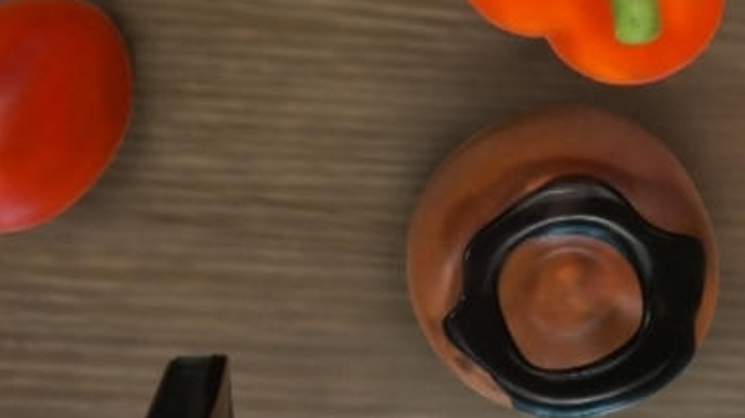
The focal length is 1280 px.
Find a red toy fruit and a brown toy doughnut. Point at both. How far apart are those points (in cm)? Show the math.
Red toy fruit: at (50, 119), depth ≈ 22.7 cm
Brown toy doughnut: at (608, 262), depth ≈ 24.5 cm
Offset across the image ≈ 10.5 cm
Depth offset = 24.5 − 22.7 = 1.8 cm
Distance = √(offset across the image² + depth offset²) = √(10.5² + 1.8²) = 10.7 cm
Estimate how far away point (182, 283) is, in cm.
27.3
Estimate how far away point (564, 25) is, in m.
0.198
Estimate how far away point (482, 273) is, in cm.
24.0
